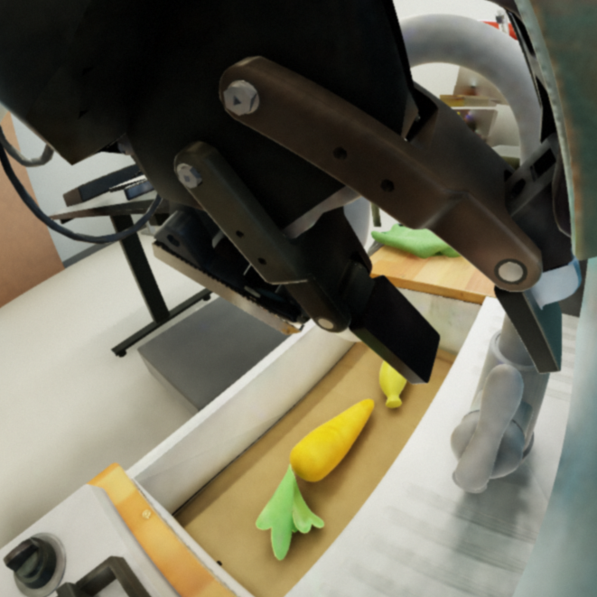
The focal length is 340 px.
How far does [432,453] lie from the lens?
0.585 feet

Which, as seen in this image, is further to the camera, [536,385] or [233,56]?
[536,385]

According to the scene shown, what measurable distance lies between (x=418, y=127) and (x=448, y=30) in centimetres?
5.7

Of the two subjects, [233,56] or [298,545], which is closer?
[233,56]

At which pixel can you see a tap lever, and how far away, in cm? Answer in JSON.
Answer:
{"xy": [499, 436], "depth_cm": 10.2}

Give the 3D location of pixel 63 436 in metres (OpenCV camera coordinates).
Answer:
(-0.883, 0.518, 0.981)

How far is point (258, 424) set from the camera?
1.012 feet

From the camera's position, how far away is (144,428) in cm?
98.7

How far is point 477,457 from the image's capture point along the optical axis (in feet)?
0.359

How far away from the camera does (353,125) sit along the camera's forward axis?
0.147ft

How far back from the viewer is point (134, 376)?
4.103 feet

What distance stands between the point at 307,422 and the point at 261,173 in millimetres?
296

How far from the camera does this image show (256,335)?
1115 millimetres

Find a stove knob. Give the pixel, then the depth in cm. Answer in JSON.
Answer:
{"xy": [33, 558], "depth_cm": 11.1}

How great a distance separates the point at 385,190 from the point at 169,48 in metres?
0.048

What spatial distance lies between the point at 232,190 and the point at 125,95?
33 mm

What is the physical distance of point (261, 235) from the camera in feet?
0.246

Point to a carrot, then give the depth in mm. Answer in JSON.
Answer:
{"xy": [344, 432], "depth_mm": 276}

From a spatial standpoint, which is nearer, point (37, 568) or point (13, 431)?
point (37, 568)

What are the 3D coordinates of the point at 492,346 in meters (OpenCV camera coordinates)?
(0.093, 0.022, 0.142)
